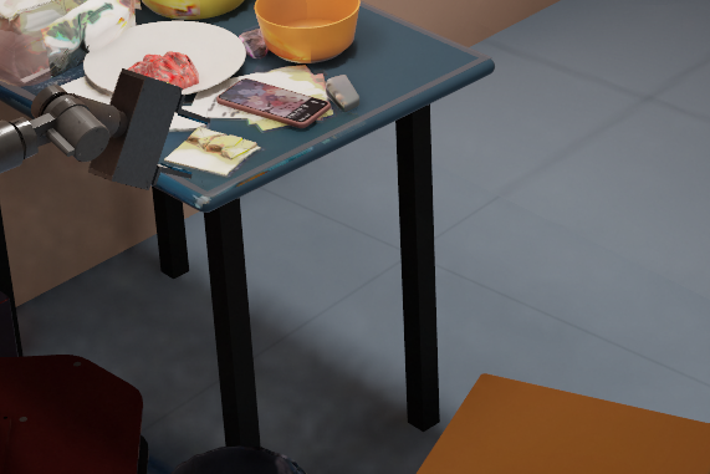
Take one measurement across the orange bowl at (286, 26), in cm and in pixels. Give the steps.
Real size ≈ 15.3 cm
Edge pixels: (258, 22), (356, 22)
Size in pixels = 356 − 258 = 98 px
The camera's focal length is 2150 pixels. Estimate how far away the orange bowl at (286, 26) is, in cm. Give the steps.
Distance from the camera = focal length × real size ÷ size in pixels = 2150 × 15.3 ÷ 98 = 335.7 cm
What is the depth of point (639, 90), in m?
4.764
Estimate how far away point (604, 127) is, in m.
4.630
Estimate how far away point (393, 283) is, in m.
4.156
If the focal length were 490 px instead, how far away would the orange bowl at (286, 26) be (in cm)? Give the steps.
Distance from the camera = focal length × real size ÷ size in pixels = 490 × 15.3 ÷ 98 = 76.5 cm
